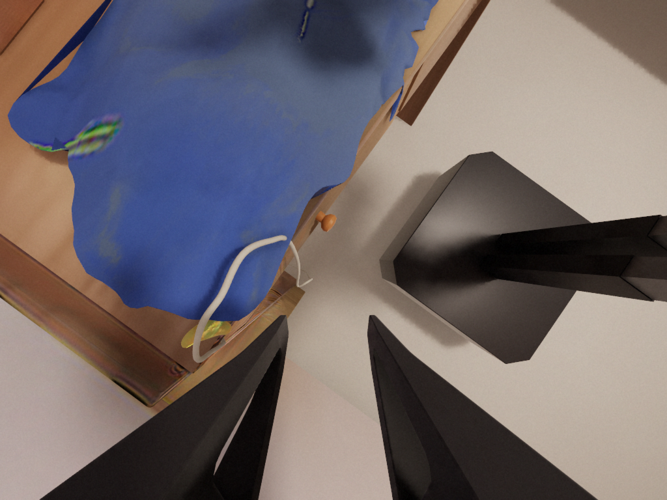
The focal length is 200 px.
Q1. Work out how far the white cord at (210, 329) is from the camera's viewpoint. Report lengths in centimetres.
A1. Around 16.5 cm.

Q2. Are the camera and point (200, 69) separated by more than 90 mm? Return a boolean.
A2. True

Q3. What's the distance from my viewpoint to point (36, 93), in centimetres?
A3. 19.5 cm, roughly.

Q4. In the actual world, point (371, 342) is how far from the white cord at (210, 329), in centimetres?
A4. Close to 14.0 cm.

